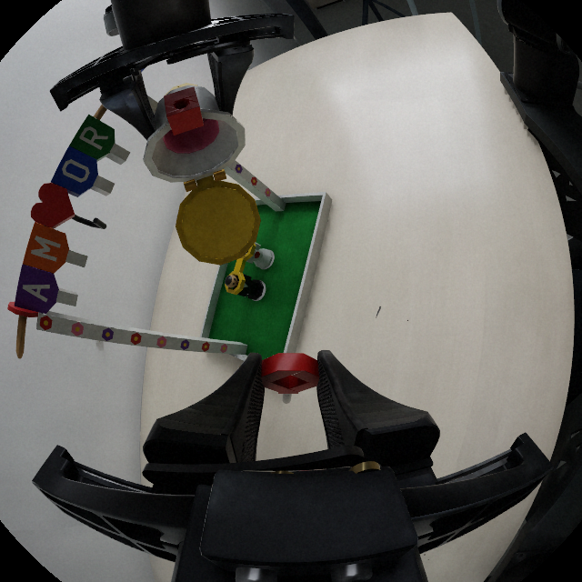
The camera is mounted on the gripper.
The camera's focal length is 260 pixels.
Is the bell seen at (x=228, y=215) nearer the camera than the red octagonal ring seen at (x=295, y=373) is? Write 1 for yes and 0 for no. 0
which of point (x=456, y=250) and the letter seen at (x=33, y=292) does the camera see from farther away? point (x=456, y=250)
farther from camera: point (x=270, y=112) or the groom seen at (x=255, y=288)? point (x=270, y=112)
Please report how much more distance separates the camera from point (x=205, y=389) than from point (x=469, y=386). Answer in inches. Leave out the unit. 7.2
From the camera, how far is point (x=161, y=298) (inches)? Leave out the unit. 20.2
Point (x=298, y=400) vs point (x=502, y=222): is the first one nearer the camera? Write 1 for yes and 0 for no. 0
